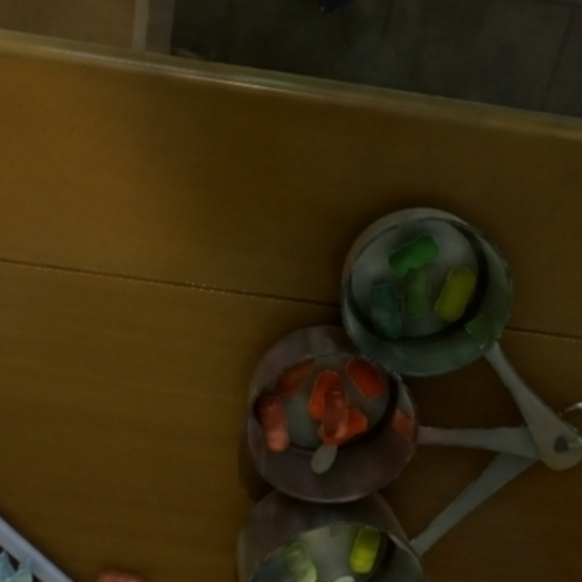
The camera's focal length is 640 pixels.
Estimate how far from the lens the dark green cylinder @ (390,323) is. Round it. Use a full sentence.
The dark green cylinder @ (390,323) has a depth from the camera of 27 centimetres.
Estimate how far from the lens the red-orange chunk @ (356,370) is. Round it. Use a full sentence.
The red-orange chunk @ (356,370) has a depth from the camera of 28 centimetres.
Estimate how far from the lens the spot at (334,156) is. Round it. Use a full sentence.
The spot at (334,156) has a depth from the camera of 25 centimetres.
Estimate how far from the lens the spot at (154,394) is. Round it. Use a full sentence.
The spot at (154,394) has a depth from the camera of 29 centimetres.
